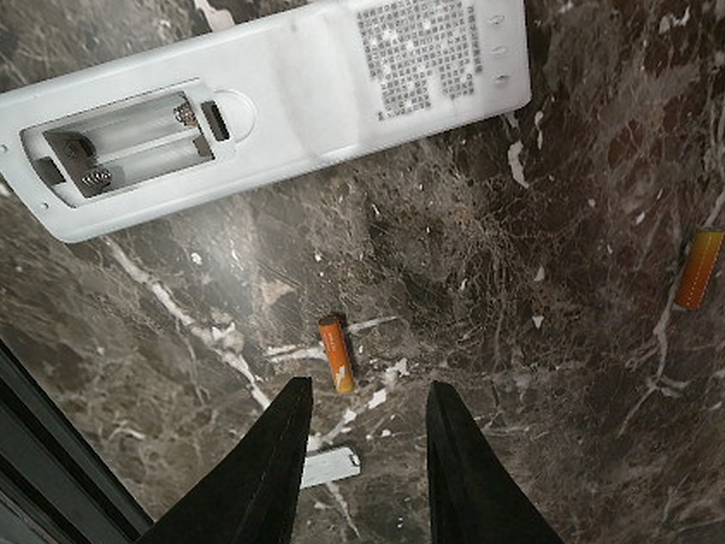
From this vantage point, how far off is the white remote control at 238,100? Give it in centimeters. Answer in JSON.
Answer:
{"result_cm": 10.3}
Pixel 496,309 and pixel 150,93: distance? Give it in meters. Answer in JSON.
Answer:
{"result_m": 0.168}
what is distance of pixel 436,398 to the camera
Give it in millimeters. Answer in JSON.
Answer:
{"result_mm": 86}
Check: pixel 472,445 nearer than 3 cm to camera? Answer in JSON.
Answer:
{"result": false}
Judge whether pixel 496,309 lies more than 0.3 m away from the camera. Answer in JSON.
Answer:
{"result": false}
